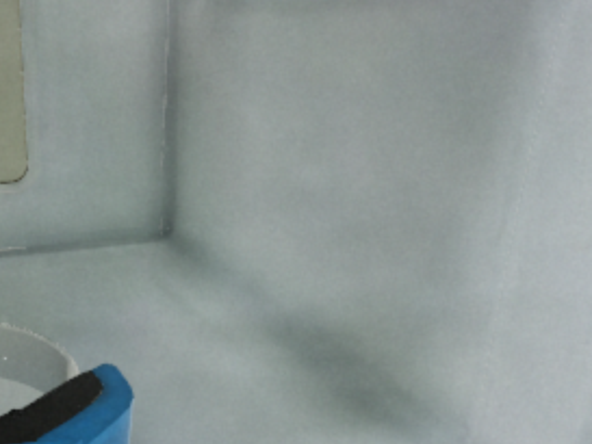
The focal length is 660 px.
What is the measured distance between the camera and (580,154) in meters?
0.162

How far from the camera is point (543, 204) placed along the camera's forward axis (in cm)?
17.1

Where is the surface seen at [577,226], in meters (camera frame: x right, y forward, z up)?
(0.062, 0.164, -0.002)

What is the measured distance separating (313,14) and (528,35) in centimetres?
9.2

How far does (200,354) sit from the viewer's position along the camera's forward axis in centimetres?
24.4

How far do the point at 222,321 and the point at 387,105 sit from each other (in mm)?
113

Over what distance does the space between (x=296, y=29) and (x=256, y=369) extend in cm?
12.5

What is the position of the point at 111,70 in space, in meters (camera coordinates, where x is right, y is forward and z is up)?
(-0.096, 0.341, 0.078)

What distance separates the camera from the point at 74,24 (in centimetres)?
32.6

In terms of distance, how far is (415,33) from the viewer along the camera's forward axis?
203 millimetres

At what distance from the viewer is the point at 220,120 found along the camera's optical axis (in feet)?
1.031

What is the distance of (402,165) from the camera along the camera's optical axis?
8.31 inches

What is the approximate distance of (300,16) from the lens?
0.252 m

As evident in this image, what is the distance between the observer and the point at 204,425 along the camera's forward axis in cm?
19.9

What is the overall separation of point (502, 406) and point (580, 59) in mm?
88

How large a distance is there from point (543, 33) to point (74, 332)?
0.610ft

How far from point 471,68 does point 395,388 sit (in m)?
0.099

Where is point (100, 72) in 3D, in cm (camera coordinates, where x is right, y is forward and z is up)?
(-10.1, 33.8, 7.7)
